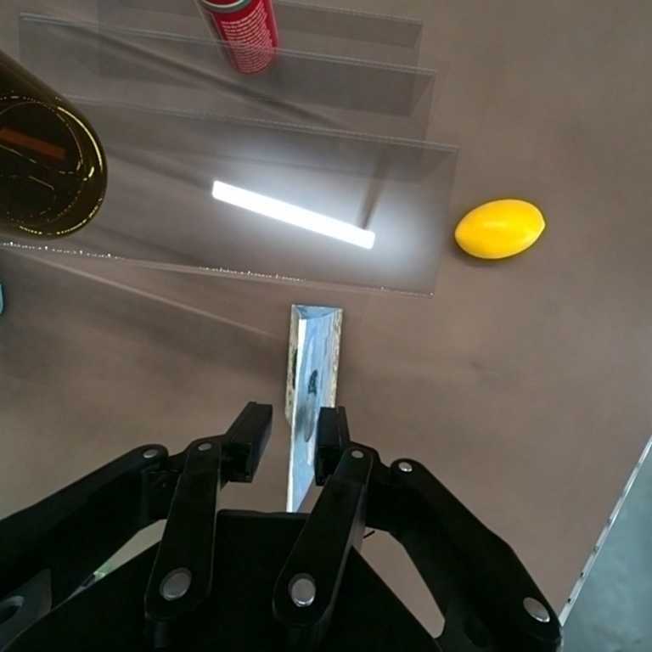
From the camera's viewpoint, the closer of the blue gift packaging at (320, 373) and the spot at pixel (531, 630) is the spot at pixel (531, 630).
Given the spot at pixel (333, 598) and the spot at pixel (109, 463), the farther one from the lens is the spot at pixel (109, 463).
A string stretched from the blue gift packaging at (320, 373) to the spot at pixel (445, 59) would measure thirty-three centimetres.
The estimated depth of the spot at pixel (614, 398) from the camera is thirty-one centimetres.
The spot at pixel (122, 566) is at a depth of six centimetres.
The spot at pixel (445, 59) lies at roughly twenty-seven centimetres from the camera.
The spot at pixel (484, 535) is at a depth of seven centimetres.
